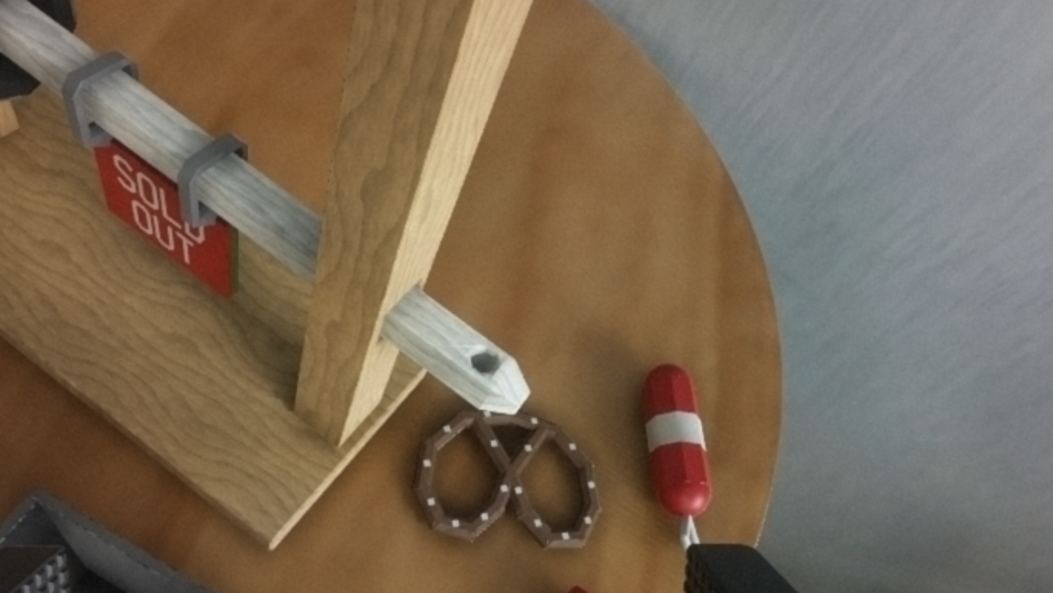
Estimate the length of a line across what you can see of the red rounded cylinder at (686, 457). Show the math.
Actual span: about 2.3 cm
Edge pixels: (651, 463), (706, 454)
Span in the image = sqrt((706 - 651)^2 + (463 - 454)^2) = 56 px
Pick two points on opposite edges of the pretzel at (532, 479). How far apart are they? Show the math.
Actual span: about 7.7 cm
Edge pixels: (415, 466), (597, 487)
Span in the image = sqrt((597 - 415)^2 + (487 - 466)^2) = 183 px
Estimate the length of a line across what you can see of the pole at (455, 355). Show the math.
Actual span: about 1.8 cm
Edge pixels: (438, 379), (475, 330)
Span in the image = sqrt((475 - 438)^2 + (379 - 330)^2) = 61 px
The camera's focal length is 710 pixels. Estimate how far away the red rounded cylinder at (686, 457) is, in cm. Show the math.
Depth = focal length * actual span / span in the image = 710 * 2.3 / 56 = 29.2 cm
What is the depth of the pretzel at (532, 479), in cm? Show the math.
Depth = focal length * actual span / span in the image = 710 * 7.7 / 183 = 29.9 cm
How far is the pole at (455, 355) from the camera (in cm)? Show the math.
Depth = focal length * actual span / span in the image = 710 * 1.8 / 61 = 21.0 cm
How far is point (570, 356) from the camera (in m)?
0.334
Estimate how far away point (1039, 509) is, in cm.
63.0
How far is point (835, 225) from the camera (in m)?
0.531
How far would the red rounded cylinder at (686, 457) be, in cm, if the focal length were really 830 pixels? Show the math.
Depth = focal length * actual span / span in the image = 830 * 2.3 / 56 = 34.1 cm
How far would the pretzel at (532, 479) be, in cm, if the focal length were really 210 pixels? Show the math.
Depth = focal length * actual span / span in the image = 210 * 7.7 / 183 = 8.8 cm
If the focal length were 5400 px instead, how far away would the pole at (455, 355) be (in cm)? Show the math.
Depth = focal length * actual span / span in the image = 5400 * 1.8 / 61 = 159.3 cm
